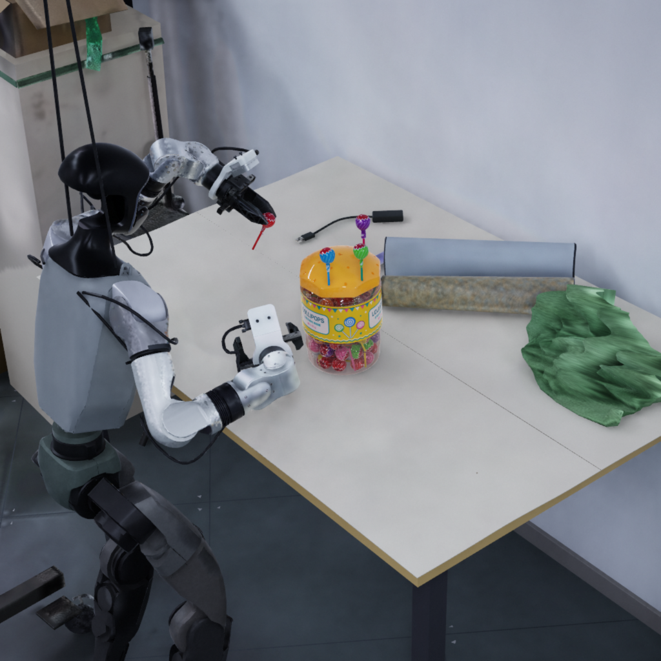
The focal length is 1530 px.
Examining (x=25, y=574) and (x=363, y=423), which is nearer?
(x=363, y=423)

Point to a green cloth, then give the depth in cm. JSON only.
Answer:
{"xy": [599, 366], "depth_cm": 267.3}

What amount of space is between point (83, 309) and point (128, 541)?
42.9 centimetres

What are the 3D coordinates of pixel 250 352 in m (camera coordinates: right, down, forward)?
(-0.150, 0.040, 2.863)

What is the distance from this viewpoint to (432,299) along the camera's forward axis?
9.604 ft

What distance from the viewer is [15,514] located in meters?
3.70

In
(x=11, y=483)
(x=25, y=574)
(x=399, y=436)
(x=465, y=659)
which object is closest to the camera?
(x=399, y=436)

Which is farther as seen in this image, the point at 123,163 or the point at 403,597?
the point at 403,597

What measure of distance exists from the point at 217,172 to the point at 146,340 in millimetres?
454

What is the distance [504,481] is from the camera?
8.249 feet

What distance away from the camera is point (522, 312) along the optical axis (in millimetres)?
2916

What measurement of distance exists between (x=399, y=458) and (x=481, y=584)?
0.94 metres

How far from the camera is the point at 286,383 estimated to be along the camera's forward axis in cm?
246.6

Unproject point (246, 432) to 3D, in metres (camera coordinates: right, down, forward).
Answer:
(-0.146, 0.176, 2.658)

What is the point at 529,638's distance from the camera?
10.758 ft

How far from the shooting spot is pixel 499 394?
271.6 cm

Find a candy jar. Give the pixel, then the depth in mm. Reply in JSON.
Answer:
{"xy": [326, 322], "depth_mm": 2710}

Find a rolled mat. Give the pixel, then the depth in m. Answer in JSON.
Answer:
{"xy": [428, 278], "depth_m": 2.930}

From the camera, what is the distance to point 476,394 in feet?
8.92

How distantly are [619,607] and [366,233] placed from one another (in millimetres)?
988
